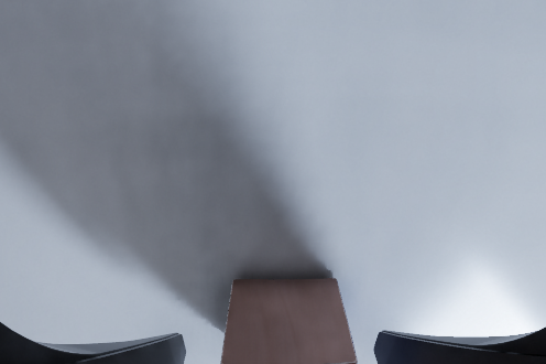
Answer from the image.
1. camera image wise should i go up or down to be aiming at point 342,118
up
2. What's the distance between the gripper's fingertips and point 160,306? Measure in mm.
54
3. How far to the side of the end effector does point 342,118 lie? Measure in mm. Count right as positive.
+18
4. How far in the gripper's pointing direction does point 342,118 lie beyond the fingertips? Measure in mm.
15
